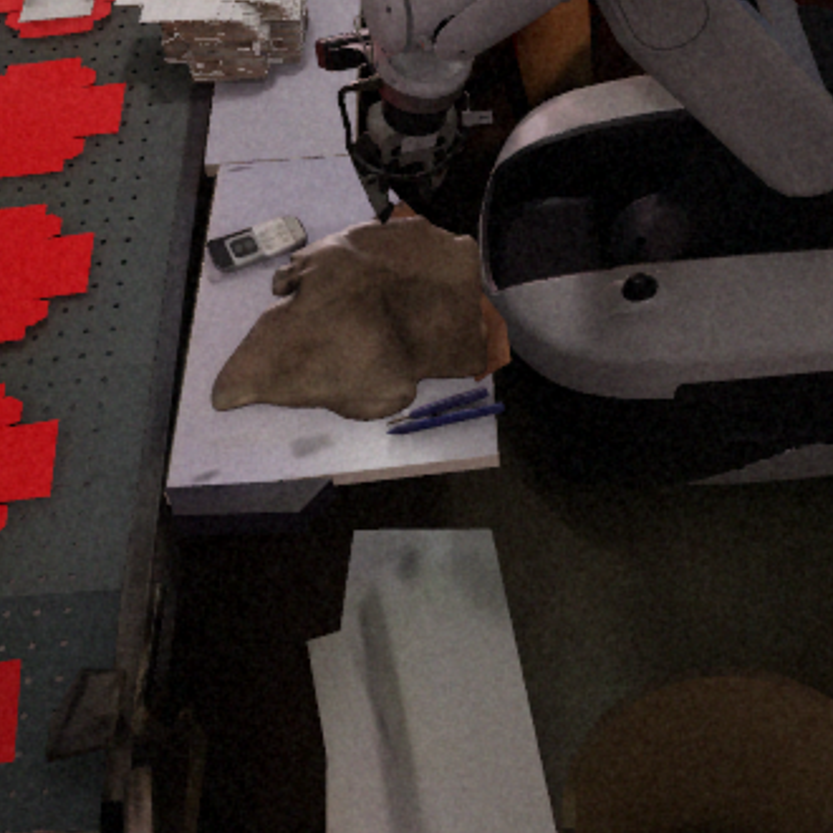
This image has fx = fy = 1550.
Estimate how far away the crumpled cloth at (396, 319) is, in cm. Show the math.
Physical size ≈ 21.4 cm
Endpoints: (257, 319), (484, 319)
Size in the image = 484 - 257 = 227 px
Depth = focal length * physical size / size in the image = 1550 * 21.4 / 227 = 146.1 cm
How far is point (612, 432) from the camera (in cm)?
208.2
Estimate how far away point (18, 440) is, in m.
1.377
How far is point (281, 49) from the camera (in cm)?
171.6
